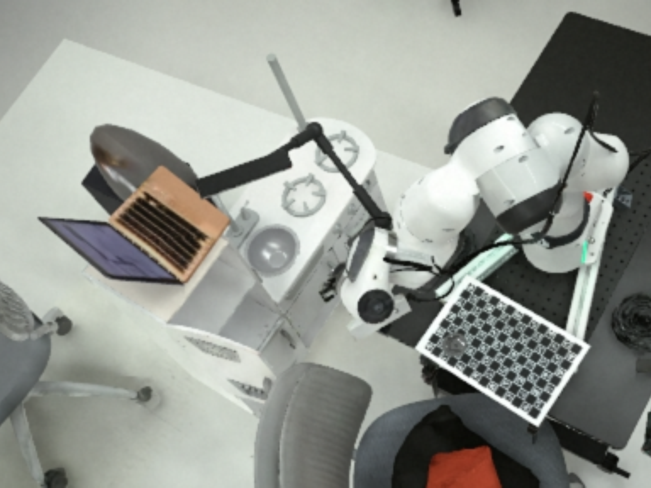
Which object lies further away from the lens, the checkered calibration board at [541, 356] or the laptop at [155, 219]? laptop
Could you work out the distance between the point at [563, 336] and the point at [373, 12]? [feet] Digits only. 6.5
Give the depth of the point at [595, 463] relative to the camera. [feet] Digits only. 7.9
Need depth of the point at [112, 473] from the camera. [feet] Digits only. 9.2
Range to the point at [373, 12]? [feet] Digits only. 11.3
